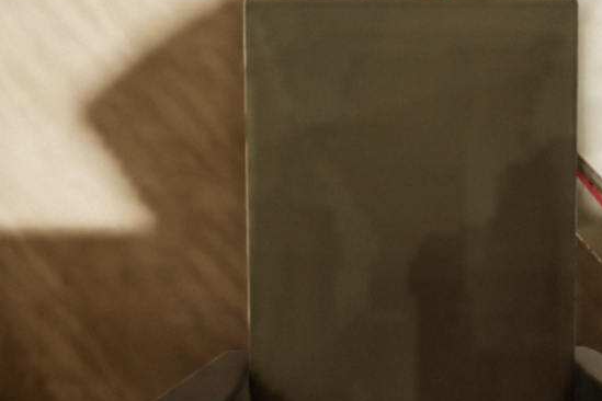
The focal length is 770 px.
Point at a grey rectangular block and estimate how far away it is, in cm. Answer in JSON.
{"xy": [358, 385], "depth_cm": 9.7}
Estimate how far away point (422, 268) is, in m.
0.097
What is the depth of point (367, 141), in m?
0.096
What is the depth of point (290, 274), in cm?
9.6
